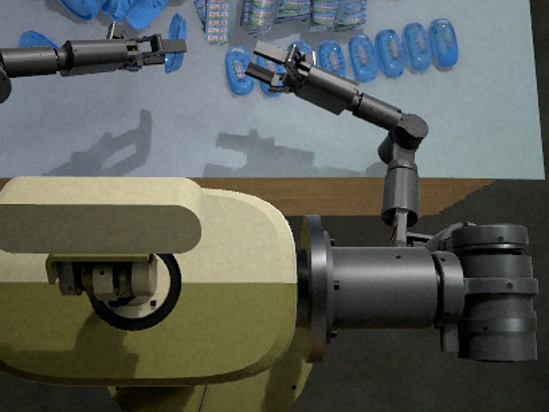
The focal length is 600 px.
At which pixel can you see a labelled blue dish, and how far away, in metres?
(367,58), 1.295 metres

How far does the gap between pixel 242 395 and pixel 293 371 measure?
0.143 meters

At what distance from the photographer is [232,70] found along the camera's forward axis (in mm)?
1279

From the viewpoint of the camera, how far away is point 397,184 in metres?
1.080

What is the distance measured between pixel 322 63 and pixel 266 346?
2.785 feet

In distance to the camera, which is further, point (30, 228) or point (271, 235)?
point (271, 235)

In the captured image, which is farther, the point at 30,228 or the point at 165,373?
the point at 165,373

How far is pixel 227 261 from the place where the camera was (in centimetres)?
58.7

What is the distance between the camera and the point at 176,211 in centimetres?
42.3

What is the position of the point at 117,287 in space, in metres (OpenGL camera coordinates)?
(-0.123, -0.064, -0.470)

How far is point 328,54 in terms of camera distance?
1.294 meters

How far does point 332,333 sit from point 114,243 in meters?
0.295

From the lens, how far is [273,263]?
1.930 feet

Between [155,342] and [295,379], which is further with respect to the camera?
[295,379]

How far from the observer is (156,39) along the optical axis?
102.5 cm

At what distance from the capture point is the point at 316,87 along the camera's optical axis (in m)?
1.089

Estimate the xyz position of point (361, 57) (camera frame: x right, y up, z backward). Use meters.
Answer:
(0.187, 0.320, -1.295)

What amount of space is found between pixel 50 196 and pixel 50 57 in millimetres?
624
